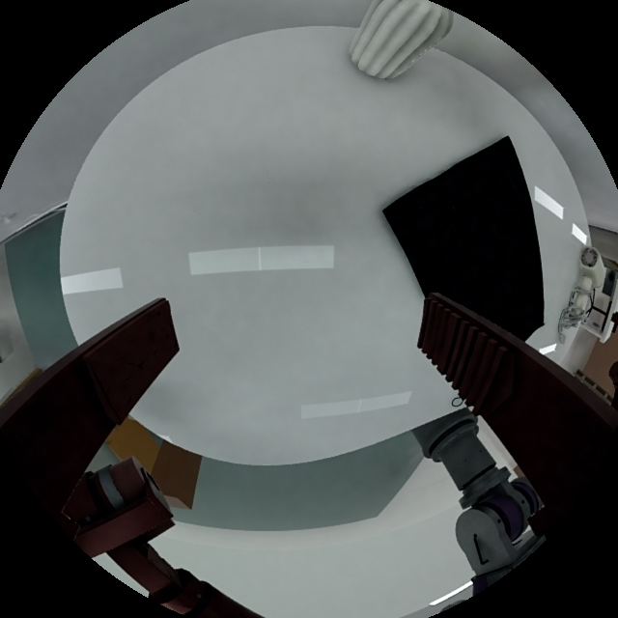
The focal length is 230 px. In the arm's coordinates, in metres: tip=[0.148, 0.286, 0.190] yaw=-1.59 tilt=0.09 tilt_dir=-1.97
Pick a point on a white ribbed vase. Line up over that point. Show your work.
White ribbed vase: pixel (381, 61)
Where the gripper would land: (286, 261)
Error right in the picture: about 0.079 m
Error up in the picture: about 0.189 m
Picture right, in the arm's axes = (cos(yaw), sin(yaw)) = (cos(-1.59), sin(-1.59)) = (-0.019, -1.000)
Picture up, in the arm's axes = (-sin(yaw), cos(yaw)) = (1.000, -0.019)
Move = error right * picture right + error up * picture up = 0.079 * (-0.019, -1.000) + 0.189 * (1.000, -0.019) = (0.187, -0.083) m
Goal = tip + move = (0.148, 0.286) + (0.187, -0.083) = (0.335, 0.203) m
Length of the move = sqrt(0.187^2 + (-0.083)^2) = 0.205 m
Lined up before the move (within 0.02 m)? 0.205 >= 0.02, so no
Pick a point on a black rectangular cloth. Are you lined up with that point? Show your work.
Black rectangular cloth: pixel (484, 252)
Where the gripper would land: (286, 261)
Error right in the picture: about 0.229 m
Error up in the picture: about 0.016 m
Picture right, in the arm's axes = (cos(yaw), sin(yaw)) = (cos(-1.59), sin(-1.59)) = (-0.019, -1.000)
Picture up, in the arm's axes = (-sin(yaw), cos(yaw)) = (1.000, -0.019)
Move = error right * picture right + error up * picture up = 0.229 * (-0.019, -1.000) + 0.016 * (1.000, -0.019) = (0.012, -0.229) m
Goal = tip + move = (0.148, 0.286) + (0.012, -0.229) = (0.160, 0.057) m
Length of the move = sqrt(0.012^2 + (-0.229)^2) = 0.229 m
Lined up (within 0.02 m)? 0.229 >= 0.02, so no
